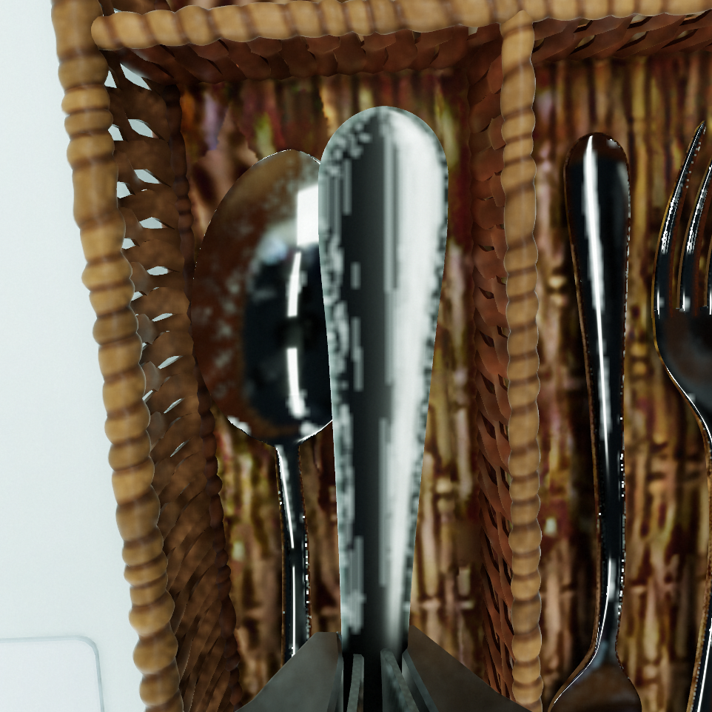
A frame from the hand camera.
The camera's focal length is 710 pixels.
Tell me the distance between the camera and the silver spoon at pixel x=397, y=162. Maybe 8.9 centimetres.
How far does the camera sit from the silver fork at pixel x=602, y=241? It's roughly 16.2 centimetres from the lens.
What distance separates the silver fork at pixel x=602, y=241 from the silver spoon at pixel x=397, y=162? Around 8.9 centimetres.
